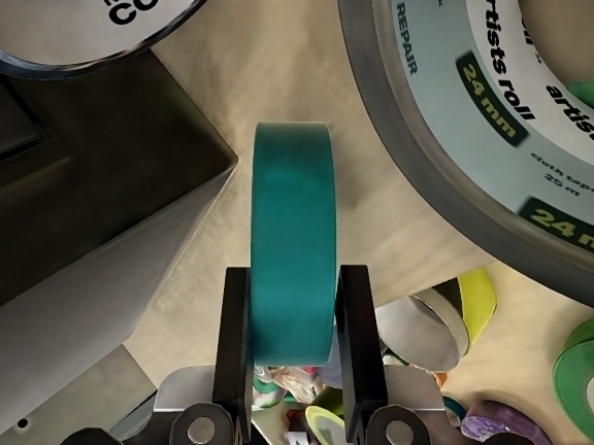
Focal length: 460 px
How far is point (515, 173) from me, looking through this camera (cm)? 7.9
How far is the dark gray tape roll seen at (484, 171) from me, looking through this camera (cm)? 7.7
How far is point (519, 83) from me, looking through this camera (cm)? 9.4
How far is the teal tape seen at (305, 329) from me, looking through this camera (cm)? 11.1
How far is point (528, 284) from me, looking through this camera (cm)? 32.6
How far is point (164, 54) from me, looking through this camera (cm)? 20.3
What's the range from the camera to point (244, 244) (cm)? 24.5
